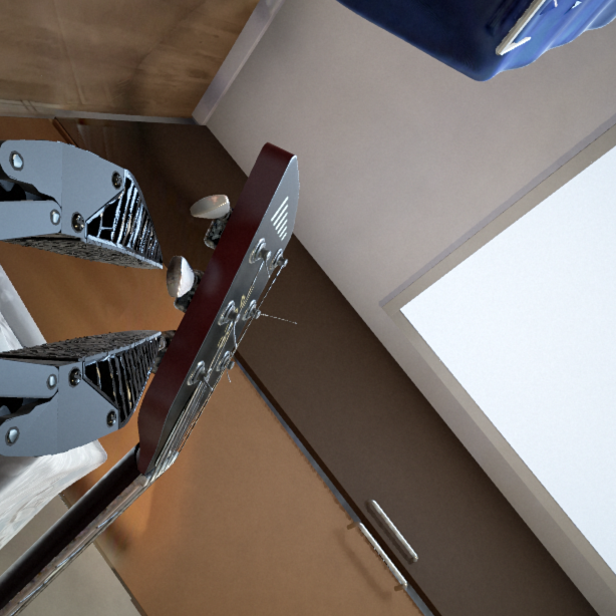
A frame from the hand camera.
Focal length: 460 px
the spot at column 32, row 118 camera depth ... 1.065 meters
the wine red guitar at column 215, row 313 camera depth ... 0.226 meters
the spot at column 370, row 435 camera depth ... 1.186 meters
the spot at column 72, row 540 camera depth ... 0.251 meters
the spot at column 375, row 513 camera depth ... 1.041 meters
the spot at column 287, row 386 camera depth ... 1.092 meters
